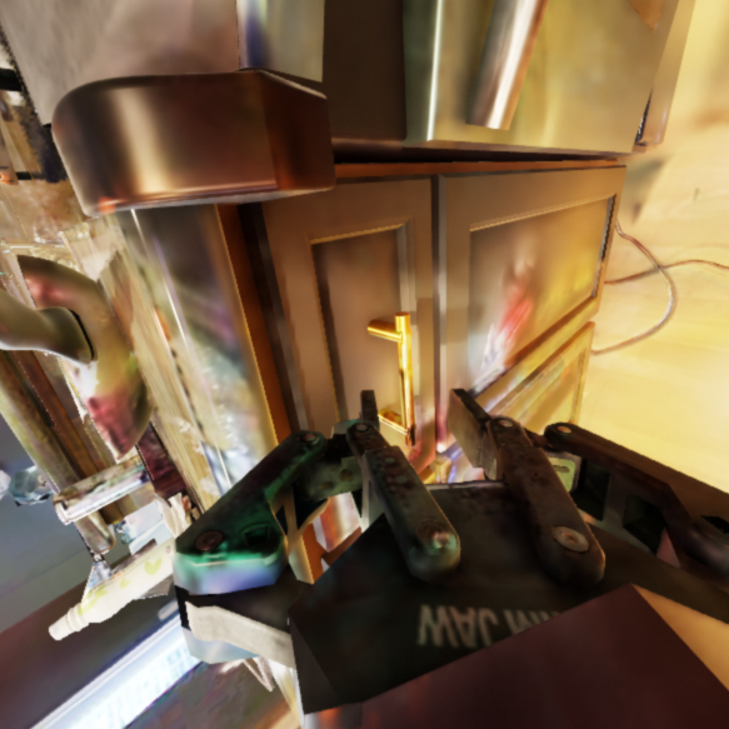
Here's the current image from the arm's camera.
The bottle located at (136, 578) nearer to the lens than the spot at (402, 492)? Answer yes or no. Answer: No.
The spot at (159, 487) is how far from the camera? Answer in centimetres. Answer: About 36.2 centimetres from the camera.
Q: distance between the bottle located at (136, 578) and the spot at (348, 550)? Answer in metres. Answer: I get 0.631 metres.
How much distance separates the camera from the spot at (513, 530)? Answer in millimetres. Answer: Roughly 77 millimetres from the viewpoint.
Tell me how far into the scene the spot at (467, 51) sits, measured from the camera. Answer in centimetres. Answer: Depth: 18.5 centimetres.
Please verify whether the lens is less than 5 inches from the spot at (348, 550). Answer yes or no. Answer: Yes.
